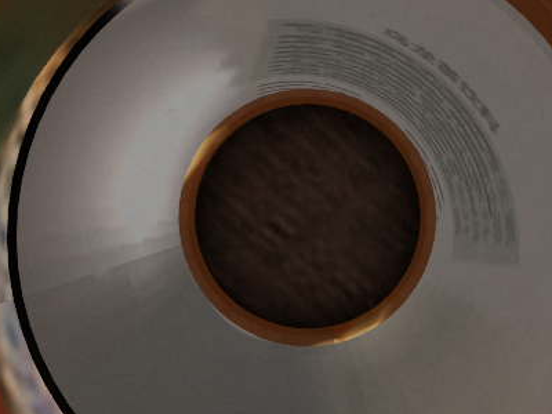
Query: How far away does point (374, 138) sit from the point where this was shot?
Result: Roughly 17.8 centimeters.
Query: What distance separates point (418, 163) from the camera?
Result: I'd say 16.9 centimeters.
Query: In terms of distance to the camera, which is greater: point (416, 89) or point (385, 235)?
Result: Point (385, 235), by depth.
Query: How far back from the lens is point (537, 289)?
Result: 8.6 centimeters, roughly.
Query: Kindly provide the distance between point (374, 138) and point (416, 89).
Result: Estimated: 5.9 centimeters.
